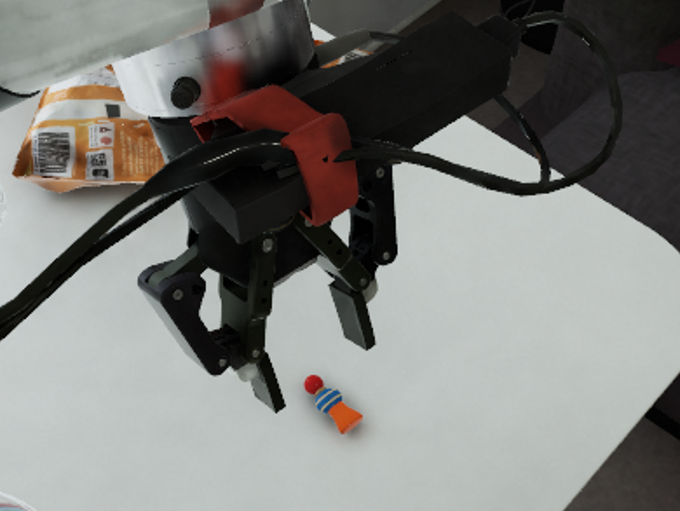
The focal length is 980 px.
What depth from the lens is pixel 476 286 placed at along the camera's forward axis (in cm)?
65.9

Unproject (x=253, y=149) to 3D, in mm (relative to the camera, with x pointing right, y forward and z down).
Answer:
(-31, 346, -38)

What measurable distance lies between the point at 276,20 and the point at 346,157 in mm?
75

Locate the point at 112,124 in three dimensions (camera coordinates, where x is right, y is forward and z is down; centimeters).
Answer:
(-16.1, 69.2, -9.3)

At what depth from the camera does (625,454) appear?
55.41 inches

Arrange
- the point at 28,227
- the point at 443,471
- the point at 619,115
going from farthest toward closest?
the point at 28,227
the point at 443,471
the point at 619,115

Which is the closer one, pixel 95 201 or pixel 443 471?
pixel 443 471

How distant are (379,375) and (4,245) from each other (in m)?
0.278

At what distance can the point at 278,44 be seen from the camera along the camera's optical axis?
40.1 cm

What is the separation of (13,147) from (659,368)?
487mm

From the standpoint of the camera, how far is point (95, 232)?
0.338 metres

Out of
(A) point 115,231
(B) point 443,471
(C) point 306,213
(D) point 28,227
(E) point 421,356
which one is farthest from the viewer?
(D) point 28,227

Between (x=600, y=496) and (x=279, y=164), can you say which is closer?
(x=279, y=164)

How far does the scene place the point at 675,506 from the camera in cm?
135.9

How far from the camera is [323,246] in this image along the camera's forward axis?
1.585ft

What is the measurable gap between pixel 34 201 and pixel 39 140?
0.048 m

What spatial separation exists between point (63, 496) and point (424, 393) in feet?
0.737

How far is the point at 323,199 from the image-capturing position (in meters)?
0.365

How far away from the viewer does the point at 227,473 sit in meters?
0.571

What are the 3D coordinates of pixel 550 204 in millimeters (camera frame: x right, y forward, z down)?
(151, 706, -36)

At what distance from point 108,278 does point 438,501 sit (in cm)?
26.6

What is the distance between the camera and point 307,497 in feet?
1.844

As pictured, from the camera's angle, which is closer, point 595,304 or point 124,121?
point 595,304
